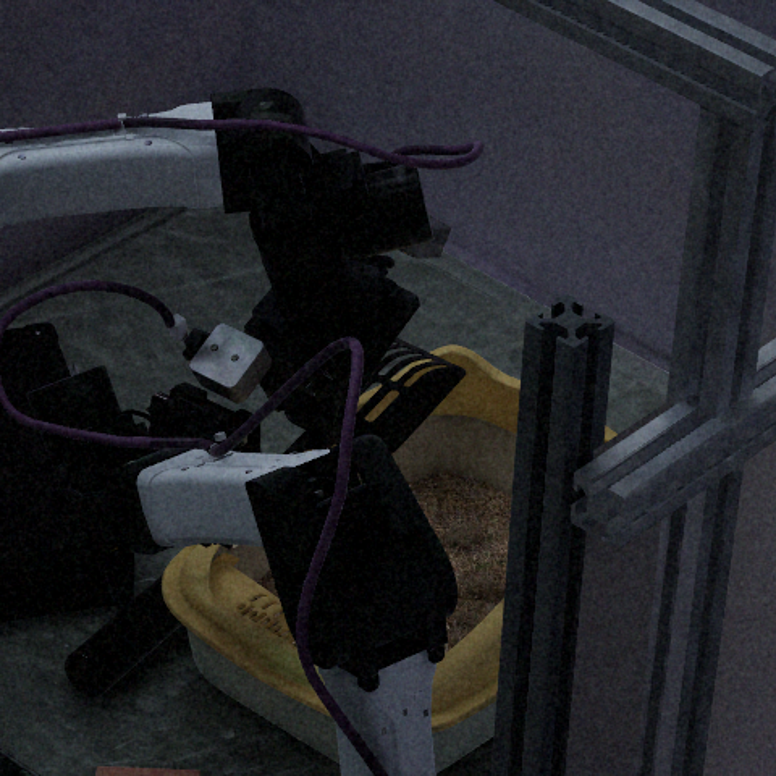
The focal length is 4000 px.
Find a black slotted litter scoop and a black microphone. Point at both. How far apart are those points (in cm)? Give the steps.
Black slotted litter scoop: at (409, 401), depth ≈ 294.8 cm
Black microphone: at (122, 637), depth ≈ 299.0 cm
Gap in the image plane ≈ 27.9 cm
Depth gap = 299.0 - 294.8 = 4.2 cm
Total distance = √(gap in the image plane² + depth gap²) = √(27.9² + 4.2²) = 28.2 cm
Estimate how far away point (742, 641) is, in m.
2.035
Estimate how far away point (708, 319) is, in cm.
184.4
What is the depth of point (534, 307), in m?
3.436
